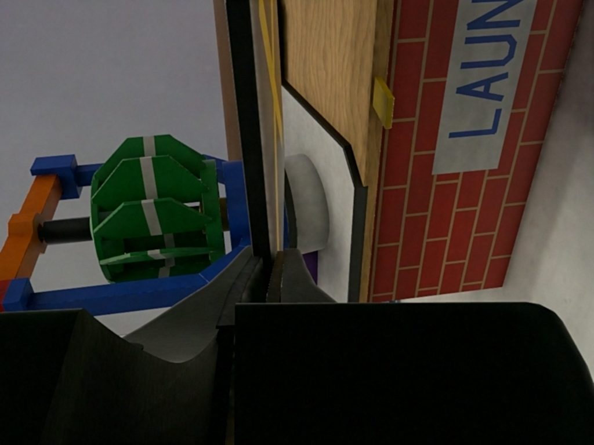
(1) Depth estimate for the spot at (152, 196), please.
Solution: 300 millimetres
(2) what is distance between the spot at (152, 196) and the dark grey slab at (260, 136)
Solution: 201 millimetres
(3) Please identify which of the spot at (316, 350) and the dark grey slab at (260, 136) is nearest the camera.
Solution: The spot at (316, 350)
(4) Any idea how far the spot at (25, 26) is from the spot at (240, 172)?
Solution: 482 millimetres
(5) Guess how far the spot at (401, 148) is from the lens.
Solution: 285 millimetres
